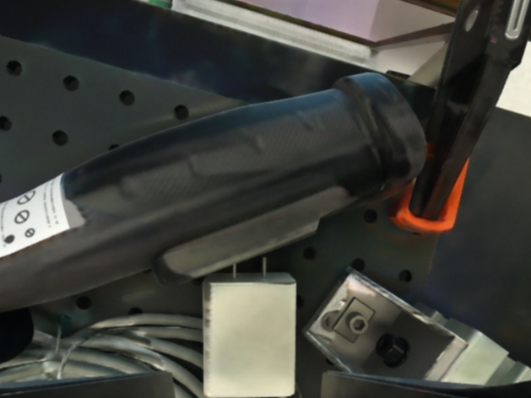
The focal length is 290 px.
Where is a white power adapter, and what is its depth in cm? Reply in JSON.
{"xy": [254, 344], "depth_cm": 11.6}
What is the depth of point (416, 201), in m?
0.133
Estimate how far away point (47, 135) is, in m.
0.134
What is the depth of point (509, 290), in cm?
16.4
